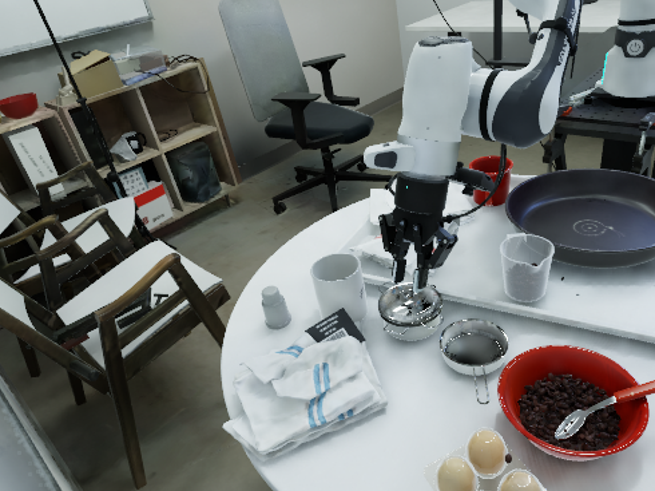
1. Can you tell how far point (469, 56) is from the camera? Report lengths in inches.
25.4 inches
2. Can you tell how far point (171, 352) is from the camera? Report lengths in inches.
79.9 inches
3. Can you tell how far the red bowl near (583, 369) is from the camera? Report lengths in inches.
24.7 inches
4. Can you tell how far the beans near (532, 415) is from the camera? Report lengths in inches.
23.8 inches
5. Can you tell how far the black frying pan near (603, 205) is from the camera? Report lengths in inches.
38.6 inches
